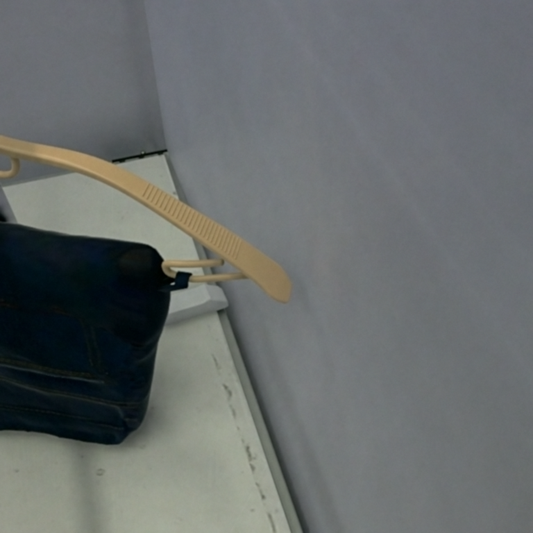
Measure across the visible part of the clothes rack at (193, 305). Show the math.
True size ≈ 3.3 cm
Edge pixels: (188, 290), (196, 316)
Apparent size = sqrt((196 - 188)^2 + (316 - 290)^2) = 27 px
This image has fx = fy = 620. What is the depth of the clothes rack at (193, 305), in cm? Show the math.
Distance from the camera = focal length * true size / apparent size = 620 * 3.3 / 27 = 75.8 cm
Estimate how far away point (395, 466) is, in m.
0.378
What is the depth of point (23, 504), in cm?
60.5
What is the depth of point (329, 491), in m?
0.523
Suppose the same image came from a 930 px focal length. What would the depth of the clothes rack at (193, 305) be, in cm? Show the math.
Distance from the camera = focal length * true size / apparent size = 930 * 3.3 / 27 = 113.7 cm
